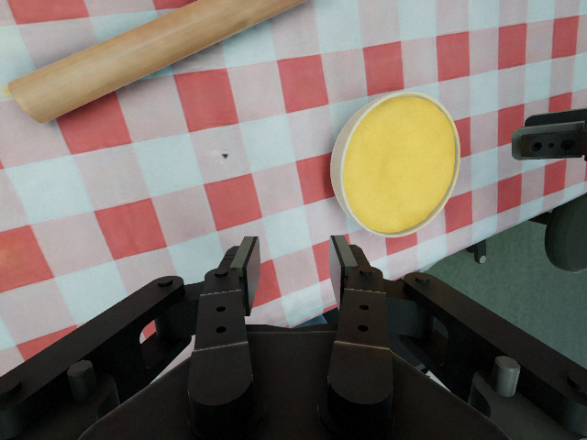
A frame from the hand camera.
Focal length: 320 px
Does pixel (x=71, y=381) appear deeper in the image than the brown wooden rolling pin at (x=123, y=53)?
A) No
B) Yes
A
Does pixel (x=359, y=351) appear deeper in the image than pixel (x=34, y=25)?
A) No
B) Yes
A
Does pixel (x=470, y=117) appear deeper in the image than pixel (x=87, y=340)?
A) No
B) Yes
B
